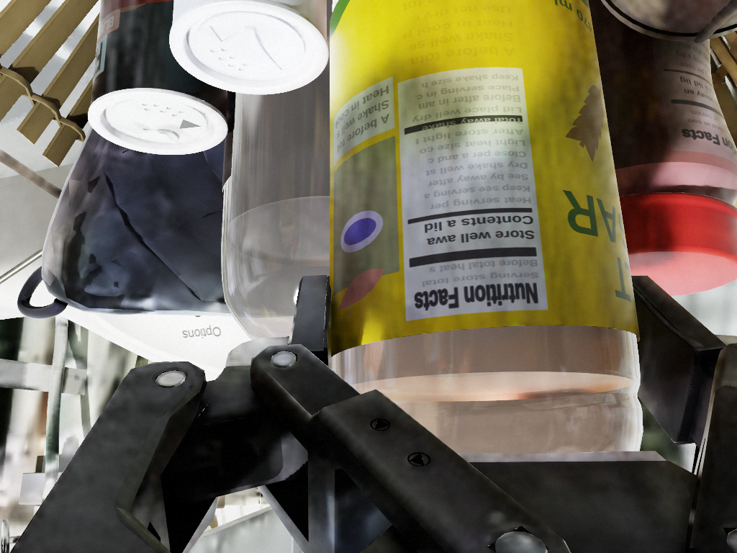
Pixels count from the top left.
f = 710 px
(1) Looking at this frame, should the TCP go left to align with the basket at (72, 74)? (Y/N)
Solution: Y
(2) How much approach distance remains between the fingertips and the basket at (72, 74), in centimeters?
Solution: 10.8 cm
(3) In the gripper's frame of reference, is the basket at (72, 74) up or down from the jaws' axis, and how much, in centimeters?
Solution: 4.0 cm up
